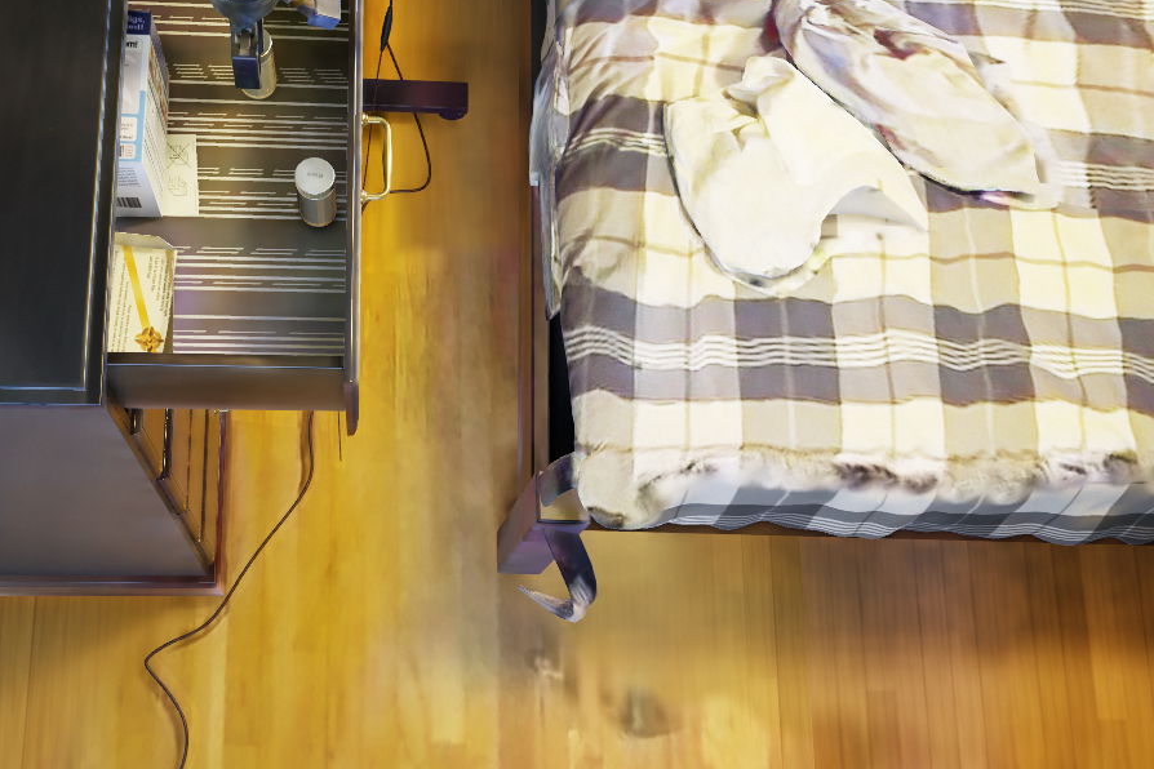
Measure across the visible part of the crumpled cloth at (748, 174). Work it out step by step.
Real size ≈ 31.7 cm
Opposite edges: (681, 197), (871, 134)
Size in the image = √((871 − 681)² + (197 − 134)²) = 200 px
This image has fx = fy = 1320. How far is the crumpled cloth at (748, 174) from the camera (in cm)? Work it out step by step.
Distance = focal length × real size / size in the image = 1320 × 31.7 / 200 = 209.2 cm
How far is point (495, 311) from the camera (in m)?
2.599
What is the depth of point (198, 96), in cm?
156.4
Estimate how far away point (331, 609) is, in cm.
242.5
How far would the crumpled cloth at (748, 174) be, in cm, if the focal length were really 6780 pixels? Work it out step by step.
Distance = focal length × real size / size in the image = 6780 × 31.7 / 200 = 1074.6 cm
